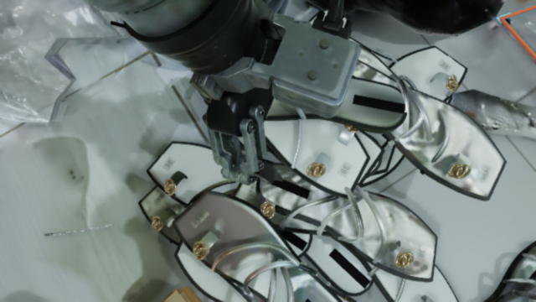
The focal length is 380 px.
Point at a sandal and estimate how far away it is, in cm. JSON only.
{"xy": [438, 130], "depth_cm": 46.0}
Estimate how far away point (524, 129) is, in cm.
56.9
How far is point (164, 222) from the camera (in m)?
0.529
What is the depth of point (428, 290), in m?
0.507
